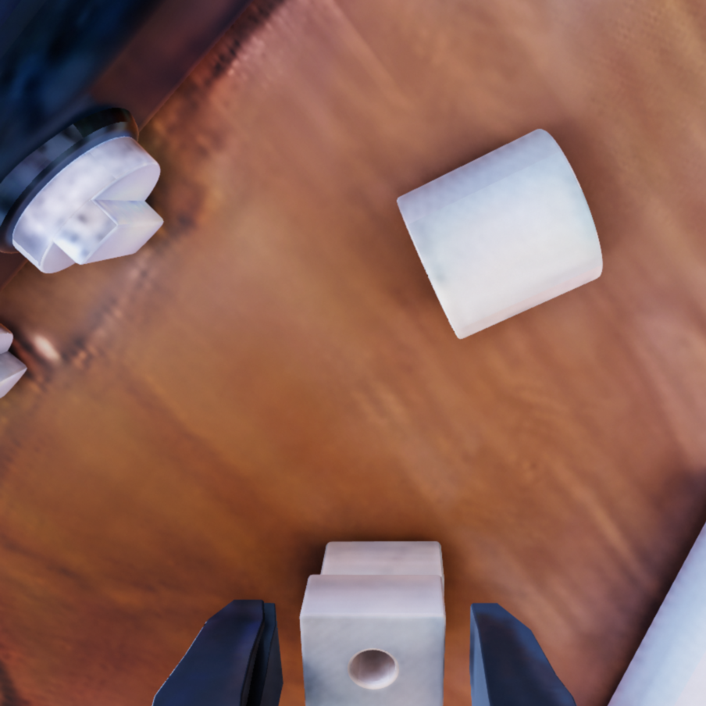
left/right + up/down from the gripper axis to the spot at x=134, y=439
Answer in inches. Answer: left 2.3, up 1.7
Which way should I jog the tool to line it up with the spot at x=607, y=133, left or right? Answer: right
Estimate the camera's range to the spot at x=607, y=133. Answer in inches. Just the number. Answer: 5.1
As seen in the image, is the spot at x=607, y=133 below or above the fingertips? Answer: above
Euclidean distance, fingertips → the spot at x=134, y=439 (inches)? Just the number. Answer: 3.0
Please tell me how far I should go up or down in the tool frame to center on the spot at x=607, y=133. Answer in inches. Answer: up 4.4
